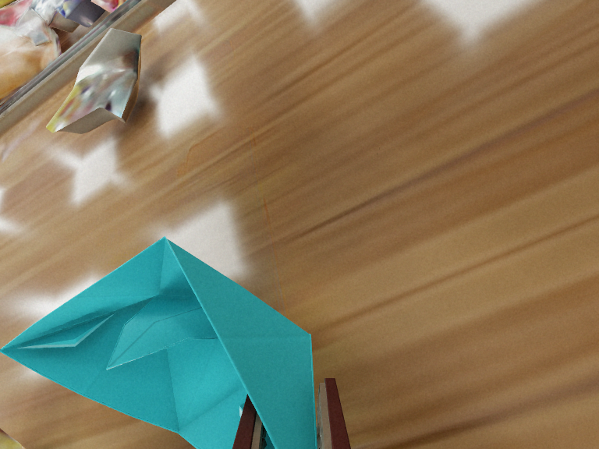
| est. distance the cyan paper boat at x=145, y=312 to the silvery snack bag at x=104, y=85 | 328 mm |
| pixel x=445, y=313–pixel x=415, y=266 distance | 29 mm |
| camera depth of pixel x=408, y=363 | 159 mm |
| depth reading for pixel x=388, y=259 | 184 mm |
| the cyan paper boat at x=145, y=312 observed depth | 155 mm |
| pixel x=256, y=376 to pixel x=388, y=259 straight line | 112 mm |
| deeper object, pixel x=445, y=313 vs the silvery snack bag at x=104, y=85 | the silvery snack bag at x=104, y=85 |
